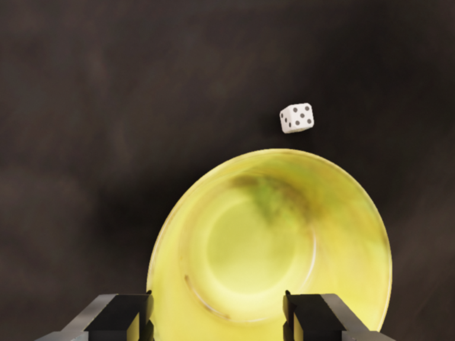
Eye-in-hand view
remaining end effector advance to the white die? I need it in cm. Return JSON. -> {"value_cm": 7.2}
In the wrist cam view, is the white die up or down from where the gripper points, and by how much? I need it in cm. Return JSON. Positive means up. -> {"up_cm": 7.8}
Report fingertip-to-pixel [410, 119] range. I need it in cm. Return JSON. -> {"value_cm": 20.6}
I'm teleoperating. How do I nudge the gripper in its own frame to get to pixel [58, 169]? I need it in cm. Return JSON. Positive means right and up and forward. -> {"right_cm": -9.5, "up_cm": 4.6, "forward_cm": 6.0}
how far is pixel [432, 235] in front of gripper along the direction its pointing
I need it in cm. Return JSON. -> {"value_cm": 11.2}
